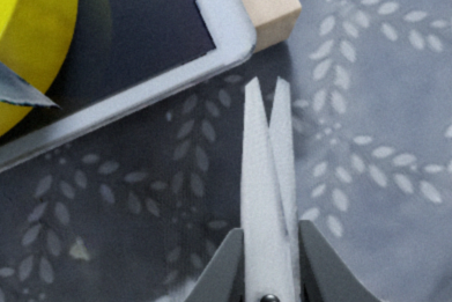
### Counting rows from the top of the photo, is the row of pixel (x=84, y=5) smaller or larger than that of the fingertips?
smaller

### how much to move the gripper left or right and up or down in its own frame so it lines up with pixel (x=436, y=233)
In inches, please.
right by 3.2 in; down by 2.7 in

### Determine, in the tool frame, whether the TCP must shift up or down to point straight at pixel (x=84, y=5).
up

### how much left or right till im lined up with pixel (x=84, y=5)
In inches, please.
left by 3.1 in

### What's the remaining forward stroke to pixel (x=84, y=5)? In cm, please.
around 10.3 cm

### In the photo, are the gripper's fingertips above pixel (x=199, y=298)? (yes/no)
yes

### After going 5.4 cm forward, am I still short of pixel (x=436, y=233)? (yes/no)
yes

